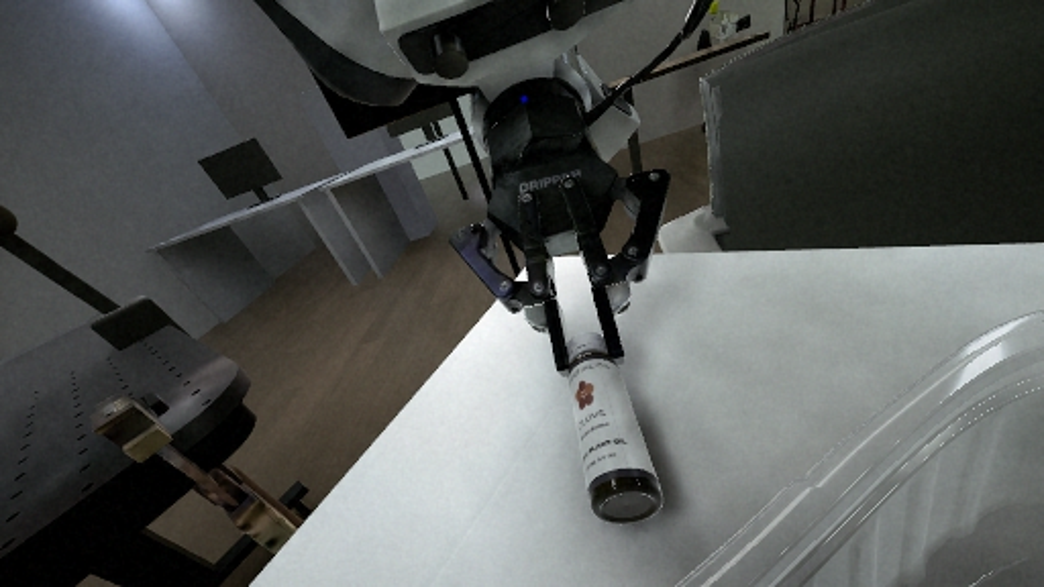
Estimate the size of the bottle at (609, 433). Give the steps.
Real size ~ 7.8 cm
Opposite edges: (584, 332), (632, 523)
Size in the image = sqrt((632 - 584)**2 + (523 - 332)**2) = 197 px
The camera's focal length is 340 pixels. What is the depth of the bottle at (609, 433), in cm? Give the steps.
Distance = focal length * real size / size in the image = 340 * 7.8 / 197 = 13.5 cm
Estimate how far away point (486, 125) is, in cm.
22.6
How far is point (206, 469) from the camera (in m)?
0.223
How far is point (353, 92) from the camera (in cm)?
25.9
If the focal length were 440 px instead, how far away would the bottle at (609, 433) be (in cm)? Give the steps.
Distance = focal length * real size / size in the image = 440 * 7.8 / 197 = 17.4 cm
